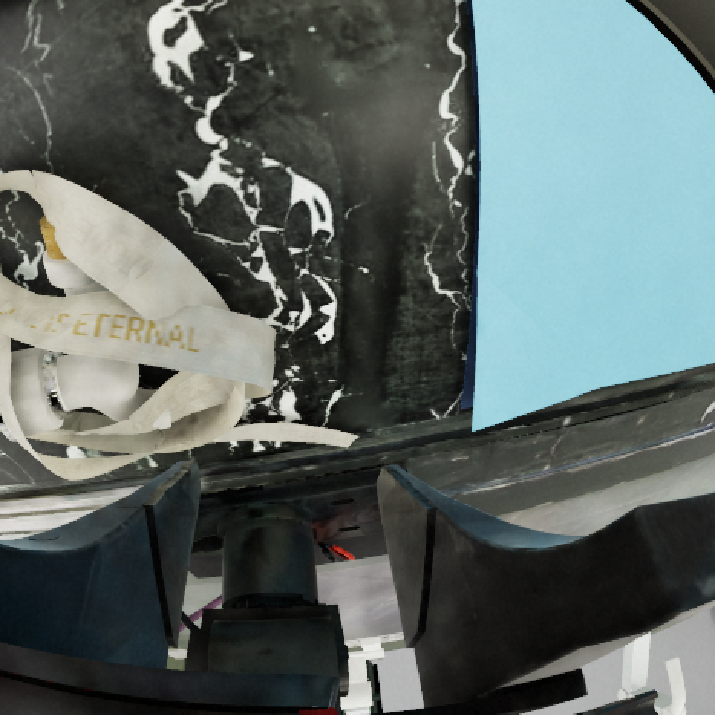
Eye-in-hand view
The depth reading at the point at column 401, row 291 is 19 cm.
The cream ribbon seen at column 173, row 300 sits 15 cm from the camera.
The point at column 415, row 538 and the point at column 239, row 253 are 12 cm apart.
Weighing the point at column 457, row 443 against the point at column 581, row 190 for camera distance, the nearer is the point at column 581, row 190.
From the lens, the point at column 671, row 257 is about 19 cm away.
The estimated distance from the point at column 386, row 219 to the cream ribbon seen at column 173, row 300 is 8 cm.
